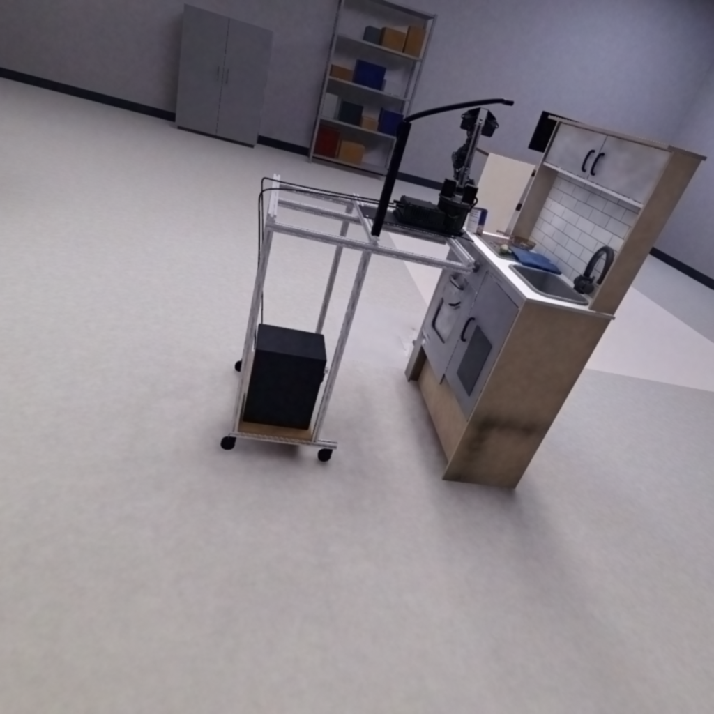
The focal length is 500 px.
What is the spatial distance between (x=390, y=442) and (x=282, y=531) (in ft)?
1.868

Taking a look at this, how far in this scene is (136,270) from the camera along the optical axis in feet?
7.855

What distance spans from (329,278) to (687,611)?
1.490 m

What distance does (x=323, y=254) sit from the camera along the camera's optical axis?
10.806 feet

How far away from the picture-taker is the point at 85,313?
1.967 metres

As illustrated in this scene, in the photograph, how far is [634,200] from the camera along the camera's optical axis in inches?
51.59

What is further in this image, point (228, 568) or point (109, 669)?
point (228, 568)

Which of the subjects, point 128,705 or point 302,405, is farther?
point 302,405

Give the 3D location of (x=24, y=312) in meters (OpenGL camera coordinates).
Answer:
(-1.241, 0.168, -1.867)

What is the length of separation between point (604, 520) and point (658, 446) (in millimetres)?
761

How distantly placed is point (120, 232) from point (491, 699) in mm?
2695

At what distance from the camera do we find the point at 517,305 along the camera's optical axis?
1384 mm

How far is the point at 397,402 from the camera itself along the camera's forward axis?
200.1 centimetres

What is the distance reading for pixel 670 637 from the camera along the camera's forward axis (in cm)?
135.6

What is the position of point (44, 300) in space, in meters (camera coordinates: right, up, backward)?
(-1.230, 0.224, -1.971)

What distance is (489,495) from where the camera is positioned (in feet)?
5.457

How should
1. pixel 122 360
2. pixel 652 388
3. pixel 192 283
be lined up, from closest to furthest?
pixel 122 360 < pixel 192 283 < pixel 652 388
